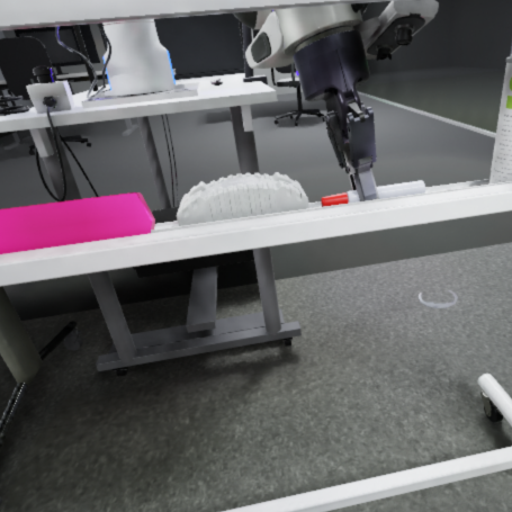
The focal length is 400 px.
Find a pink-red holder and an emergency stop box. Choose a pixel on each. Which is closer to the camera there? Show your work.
Pink-red holder: pixel (16, 237), depth ≈ 38.6 cm
Emergency stop box: pixel (60, 91), depth ≈ 86.0 cm
Comparison: 38.6 < 86.0
Answer: pink-red holder
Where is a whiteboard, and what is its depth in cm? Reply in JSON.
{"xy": [320, 222], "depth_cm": 39.9}
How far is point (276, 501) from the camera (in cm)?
63.3
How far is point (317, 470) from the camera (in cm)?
89.7
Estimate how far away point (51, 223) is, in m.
0.39
